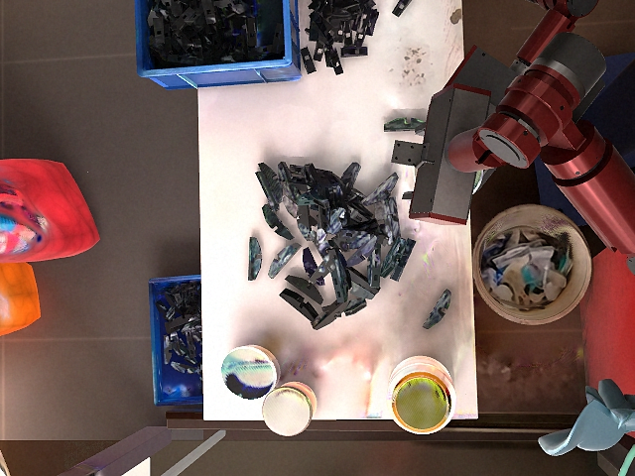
[request] the surface at <389, 122> vs the beige waste bucket located at <532, 256>, which is further away
A: the beige waste bucket located at <532, 256>
B: the surface at <389, 122>
[reply] A: the beige waste bucket located at <532, 256>
[request] the surface at <532, 239> vs the surface at <241, 376>, which is further away
A: the surface at <532, 239>
B: the surface at <241, 376>
[reply] A: the surface at <532, 239>
[request] the surface at <606, 100> vs the surface at <285, 19>, which is further away
A: the surface at <606, 100>
B: the surface at <285, 19>
[reply] A: the surface at <606, 100>
[request] Depth reading at the surface at <362, 13>?
A: 6.8 ft
B: 11.2 ft
C: 4.2 ft
[reply] C: 4.2 ft
[request] At what distance from the camera does the surface at <265, 416> appear?
A: 2.0 ft
B: 3.9 ft
[reply] B: 3.9 ft
